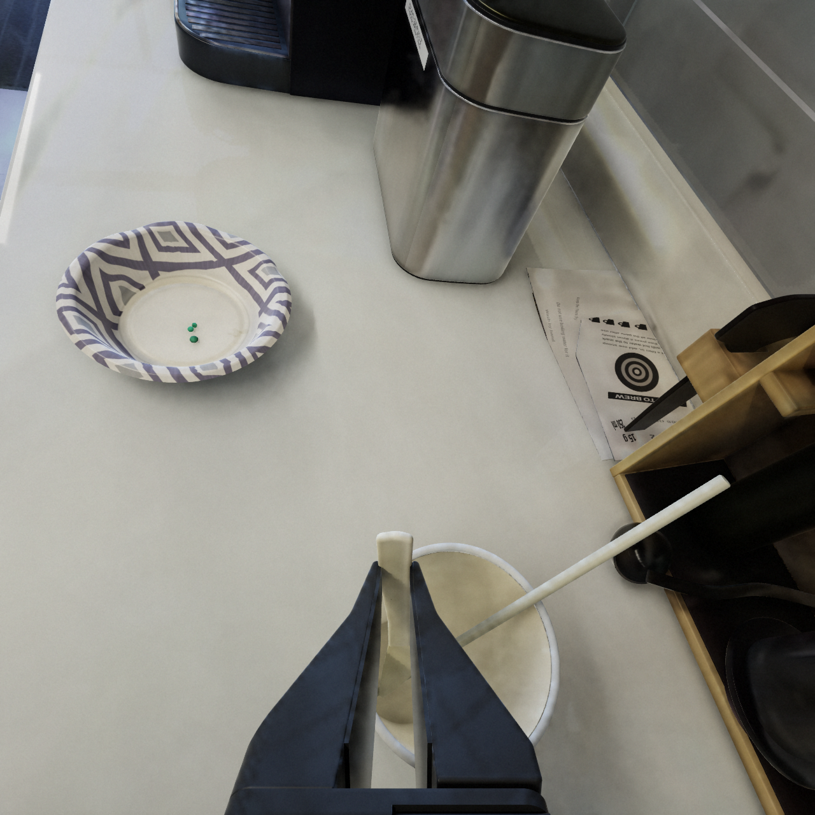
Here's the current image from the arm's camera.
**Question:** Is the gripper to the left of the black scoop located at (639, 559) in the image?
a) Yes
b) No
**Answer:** a

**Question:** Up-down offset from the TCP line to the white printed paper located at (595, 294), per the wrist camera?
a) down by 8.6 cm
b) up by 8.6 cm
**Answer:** b

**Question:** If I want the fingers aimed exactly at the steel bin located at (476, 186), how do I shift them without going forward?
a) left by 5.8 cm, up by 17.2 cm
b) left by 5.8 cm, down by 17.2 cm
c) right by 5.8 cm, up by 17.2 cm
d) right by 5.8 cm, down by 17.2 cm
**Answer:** c

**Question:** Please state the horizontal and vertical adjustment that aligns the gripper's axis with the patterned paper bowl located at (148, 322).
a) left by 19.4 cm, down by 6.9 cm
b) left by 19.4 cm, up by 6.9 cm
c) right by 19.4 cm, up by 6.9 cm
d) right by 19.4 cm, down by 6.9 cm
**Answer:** b

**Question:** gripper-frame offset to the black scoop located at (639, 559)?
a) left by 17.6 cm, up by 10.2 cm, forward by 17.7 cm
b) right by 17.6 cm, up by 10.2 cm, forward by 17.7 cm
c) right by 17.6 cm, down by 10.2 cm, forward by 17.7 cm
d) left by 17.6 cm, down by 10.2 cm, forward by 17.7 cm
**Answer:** c

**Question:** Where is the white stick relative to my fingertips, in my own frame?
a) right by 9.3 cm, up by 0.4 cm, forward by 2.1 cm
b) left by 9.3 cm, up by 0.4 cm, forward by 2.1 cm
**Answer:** a

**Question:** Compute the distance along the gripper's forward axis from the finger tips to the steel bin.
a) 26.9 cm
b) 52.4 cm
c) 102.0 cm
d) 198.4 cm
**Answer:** a

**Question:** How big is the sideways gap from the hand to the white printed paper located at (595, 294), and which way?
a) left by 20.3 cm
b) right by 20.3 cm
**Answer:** b

